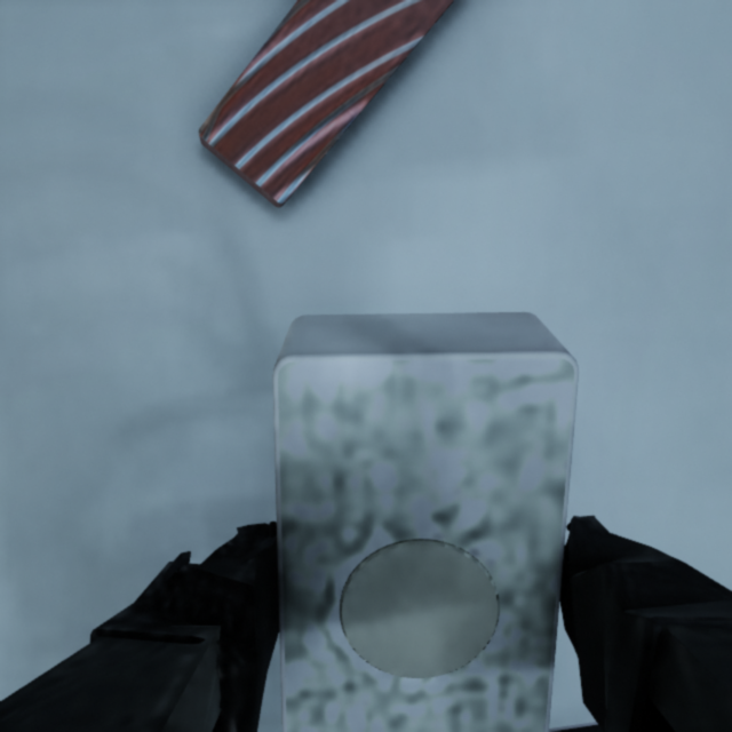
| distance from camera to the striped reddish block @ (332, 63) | 16.2 centimeters. |
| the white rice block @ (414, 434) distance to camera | 9.1 centimeters. |
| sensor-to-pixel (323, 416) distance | 9.0 centimeters. |
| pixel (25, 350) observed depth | 19.5 centimeters. |
